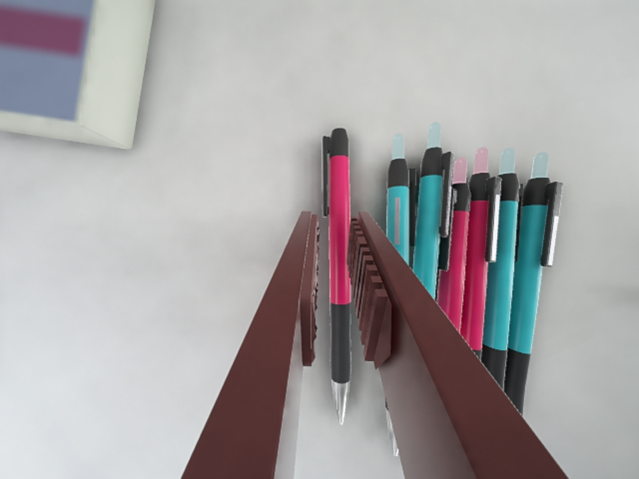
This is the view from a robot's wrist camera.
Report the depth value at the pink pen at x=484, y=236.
around 8.8 cm
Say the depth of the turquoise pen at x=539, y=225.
around 8.8 cm
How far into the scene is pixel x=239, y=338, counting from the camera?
around 9.8 cm
